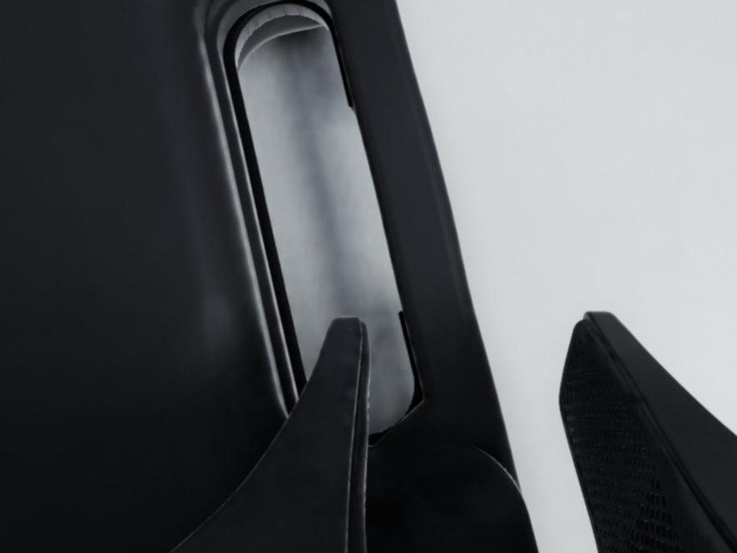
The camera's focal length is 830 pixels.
### Depth-wise, the point at 160,103 or the point at 370,393: which comes first?
the point at 160,103

### Camera distance of the point at 576,243 in cm?
19.8 centimetres

### Compute the depth of the point at 732,110 in camera coordinates. Give it in cm.
20.0 centimetres

